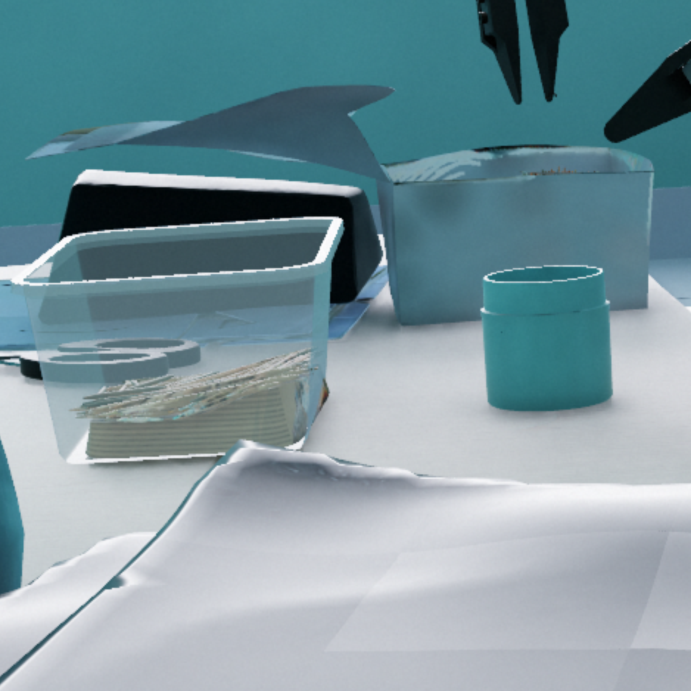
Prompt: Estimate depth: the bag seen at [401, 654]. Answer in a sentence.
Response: Along the camera's viewing axis, the bag seen at [401, 654] is 57.3 cm out.

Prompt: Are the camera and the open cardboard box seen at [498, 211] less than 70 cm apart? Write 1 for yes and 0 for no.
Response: 0

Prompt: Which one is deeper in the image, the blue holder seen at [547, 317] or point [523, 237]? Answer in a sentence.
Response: In terms of distance to the camera, between point [523, 237] and the blue holder seen at [547, 317] the larger belongs to point [523, 237].

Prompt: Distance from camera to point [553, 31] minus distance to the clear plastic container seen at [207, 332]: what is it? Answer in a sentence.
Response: In this image, point [553, 31] is behind the clear plastic container seen at [207, 332] by roughly 28.8 cm.

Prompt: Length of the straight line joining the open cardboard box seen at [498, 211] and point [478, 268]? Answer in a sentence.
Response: Going straight from the open cardboard box seen at [498, 211] to point [478, 268] covers 3.0 cm.

